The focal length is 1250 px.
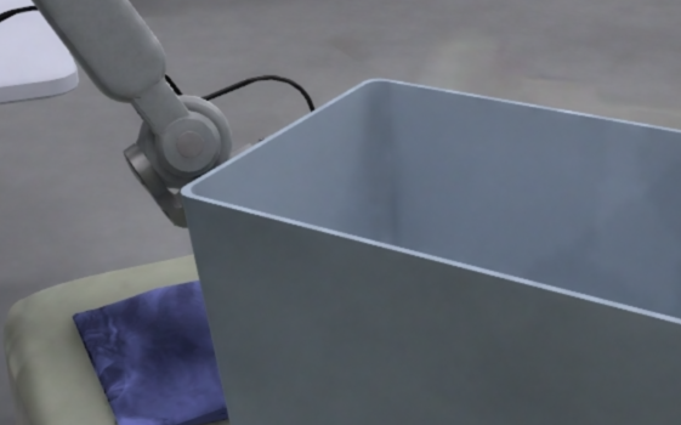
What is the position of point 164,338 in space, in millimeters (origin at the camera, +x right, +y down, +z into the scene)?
(-199, 141, 1411)

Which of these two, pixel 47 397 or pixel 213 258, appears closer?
pixel 213 258

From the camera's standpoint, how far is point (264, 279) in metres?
1.033

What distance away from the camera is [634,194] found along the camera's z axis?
1164mm

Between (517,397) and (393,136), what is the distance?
0.419 meters

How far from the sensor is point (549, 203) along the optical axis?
1.215m

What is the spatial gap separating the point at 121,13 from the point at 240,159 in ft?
0.649

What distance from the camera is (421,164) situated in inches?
50.45

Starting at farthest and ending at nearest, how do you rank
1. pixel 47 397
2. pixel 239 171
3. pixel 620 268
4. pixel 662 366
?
pixel 47 397, pixel 620 268, pixel 239 171, pixel 662 366

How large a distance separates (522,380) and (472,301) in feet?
0.228

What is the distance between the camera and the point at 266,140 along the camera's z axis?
1.143 metres

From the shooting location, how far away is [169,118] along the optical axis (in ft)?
3.942

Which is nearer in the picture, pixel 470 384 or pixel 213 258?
pixel 470 384

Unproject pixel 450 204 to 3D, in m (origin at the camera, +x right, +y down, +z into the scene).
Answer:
(0.113, -0.008, 1.278)

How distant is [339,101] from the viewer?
123.1cm

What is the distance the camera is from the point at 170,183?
1.230m

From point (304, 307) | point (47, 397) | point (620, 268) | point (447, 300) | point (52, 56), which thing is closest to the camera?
point (447, 300)

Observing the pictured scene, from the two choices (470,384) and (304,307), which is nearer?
(470,384)

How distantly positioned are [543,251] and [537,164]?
3.54 inches

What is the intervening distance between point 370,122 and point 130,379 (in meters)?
0.383

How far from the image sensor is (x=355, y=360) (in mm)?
1017

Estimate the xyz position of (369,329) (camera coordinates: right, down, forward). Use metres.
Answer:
(0.023, 0.092, 0.991)

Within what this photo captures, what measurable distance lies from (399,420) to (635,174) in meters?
0.331
